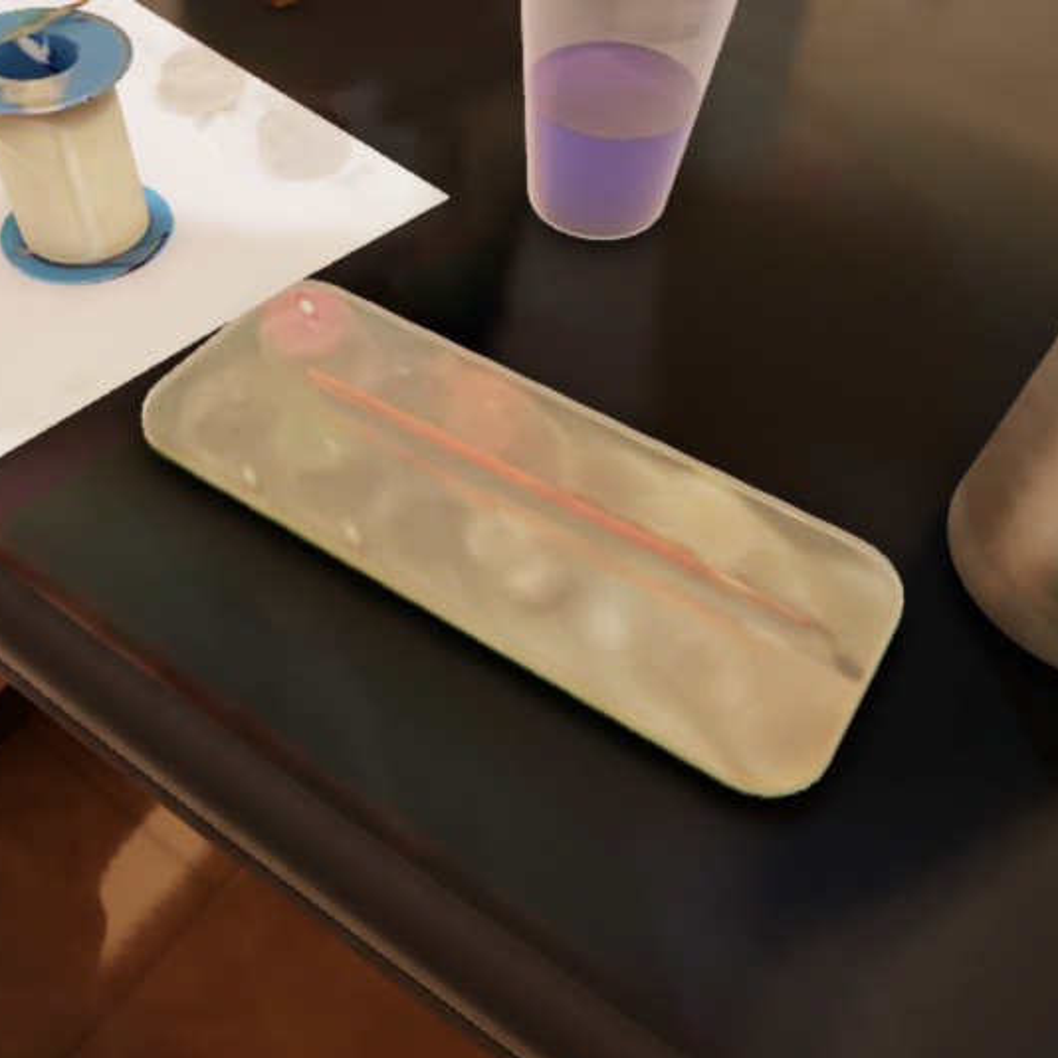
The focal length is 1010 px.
**Tell me the actual length of the paint palette seen at <753, 704>. (in centimeters) Just the number.**
19.6

**How far is the paint palette seen at <753, 704> away from the spool seen at <48, 165>? (in centimeters) Just the number.**
24.1

**camera to the spool seen at <48, 165> distance pls
(in centimeters) Just the number.**
28.7

